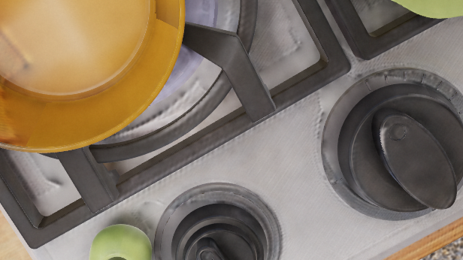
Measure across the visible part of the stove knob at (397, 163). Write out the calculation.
Physical size ~ 4.7 cm
Endpoints: (383, 208), (424, 86)
Size in the image = sqrt((424 - 383)**2 + (208 - 86)**2) = 129 px
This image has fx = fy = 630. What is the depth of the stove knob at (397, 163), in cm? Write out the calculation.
Distance = focal length * physical size / size in the image = 630 * 4.7 / 129 = 23.0 cm
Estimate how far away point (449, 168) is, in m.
0.218
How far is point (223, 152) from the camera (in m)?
0.238
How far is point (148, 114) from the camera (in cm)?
23.5
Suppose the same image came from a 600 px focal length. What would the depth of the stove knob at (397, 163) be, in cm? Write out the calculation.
Distance = focal length * physical size / size in the image = 600 * 4.7 / 129 = 21.9 cm
